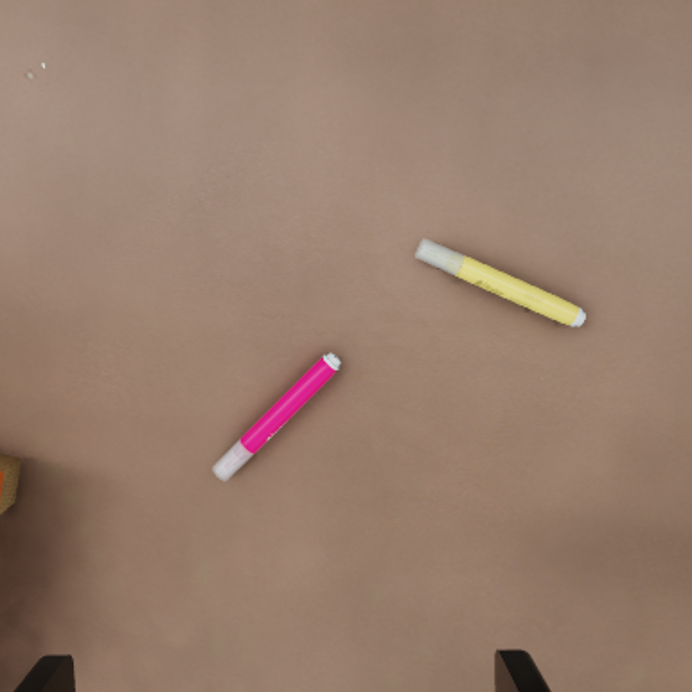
- hand lined up w/ the pink pen at (306, 381) to within 0.03 meters? (yes/no)
= Yes.
- How far past the fingertips, in the pointing direction, is the yellow pen at (559, 308)? (Unit: m) Digits only.
= 0.383
- Shift the hand to face the yellow pen at (559, 308): how much over and up or down? (Unit: m)
= right by 0.181 and up by 0.075
